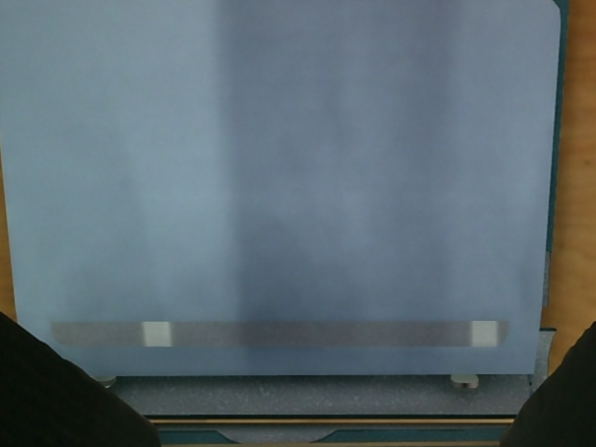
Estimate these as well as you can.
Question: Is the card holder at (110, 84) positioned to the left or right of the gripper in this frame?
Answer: left

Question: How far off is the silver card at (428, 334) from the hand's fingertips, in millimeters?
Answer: 43 mm

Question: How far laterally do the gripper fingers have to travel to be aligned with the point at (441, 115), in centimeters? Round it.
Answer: right by 2 cm

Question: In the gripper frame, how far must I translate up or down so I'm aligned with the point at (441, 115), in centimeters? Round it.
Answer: up by 4 cm

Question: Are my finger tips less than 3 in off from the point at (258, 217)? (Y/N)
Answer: Y

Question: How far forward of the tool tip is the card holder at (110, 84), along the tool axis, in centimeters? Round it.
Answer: 4 cm

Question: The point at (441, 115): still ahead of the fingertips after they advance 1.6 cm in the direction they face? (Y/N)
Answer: Y

